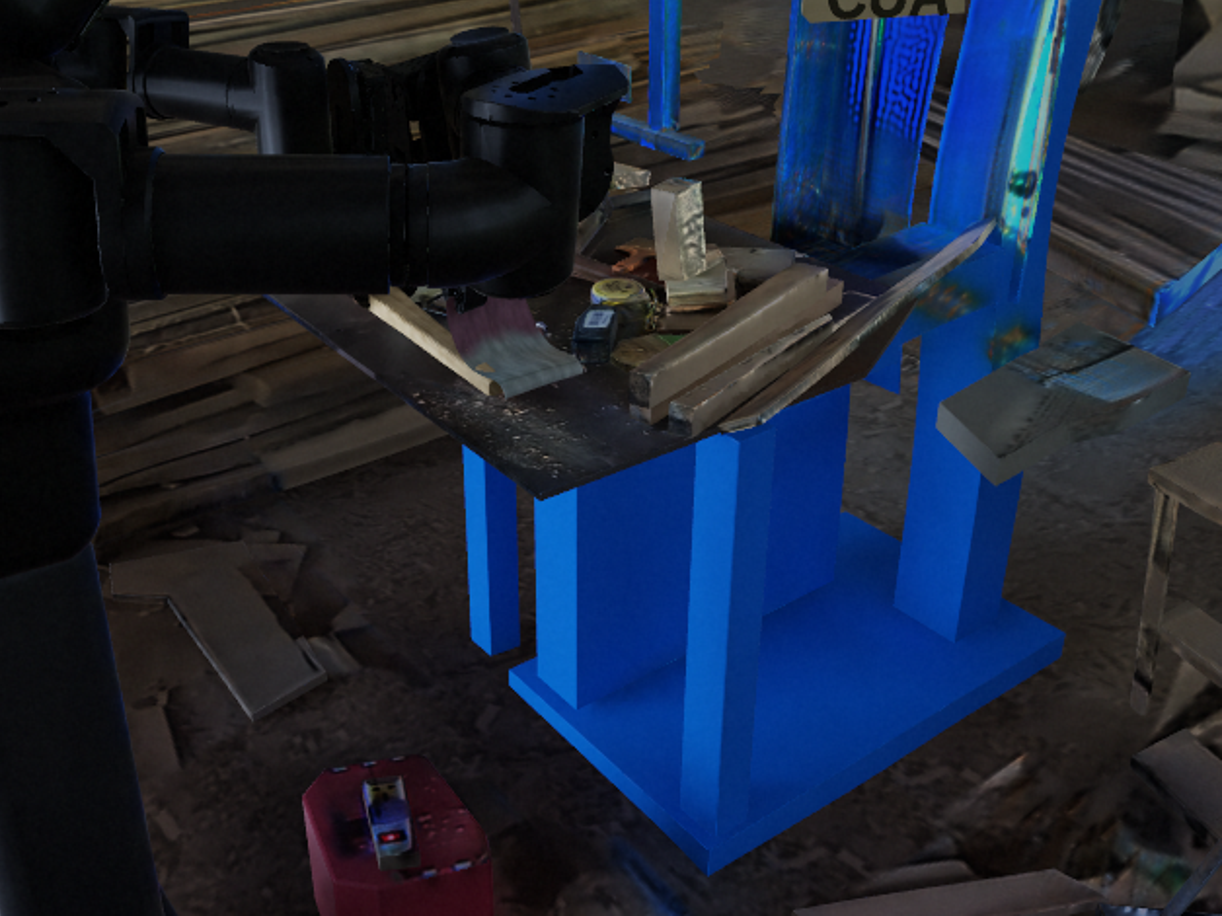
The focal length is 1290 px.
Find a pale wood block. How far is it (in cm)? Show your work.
Position in the image: (681, 262)
Edge pixels: (675, 177), (682, 280)
Apparent span = sqrt((682 - 675)^2 + (280 - 177)^2) = 103 px
Physical span: about 12.1 cm
Depth = focal length * physical span / apparent span = 1290 * 12.1 / 103 = 151.5 cm
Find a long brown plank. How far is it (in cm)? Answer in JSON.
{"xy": [761, 404], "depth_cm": 128.1}
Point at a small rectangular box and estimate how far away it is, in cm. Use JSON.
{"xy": [386, 815], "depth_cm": 156.1}
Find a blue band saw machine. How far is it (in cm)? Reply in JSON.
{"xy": [784, 653], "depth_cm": 206.7}
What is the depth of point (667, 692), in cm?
199.3
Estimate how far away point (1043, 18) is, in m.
1.658
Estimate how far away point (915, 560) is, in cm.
209.9
